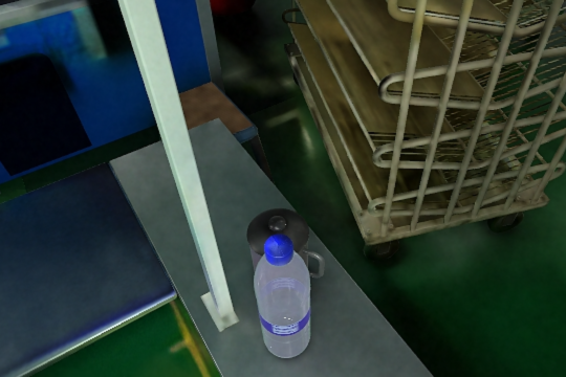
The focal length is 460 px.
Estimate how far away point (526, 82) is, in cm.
107.7
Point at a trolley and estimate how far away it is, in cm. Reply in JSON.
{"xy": [383, 81], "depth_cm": 99.9}
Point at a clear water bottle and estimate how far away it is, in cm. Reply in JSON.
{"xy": [277, 311], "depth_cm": 53.1}
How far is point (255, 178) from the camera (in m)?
0.869
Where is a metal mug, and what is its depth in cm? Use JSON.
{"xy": [321, 270], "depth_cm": 66.7}
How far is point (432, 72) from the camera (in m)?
1.009
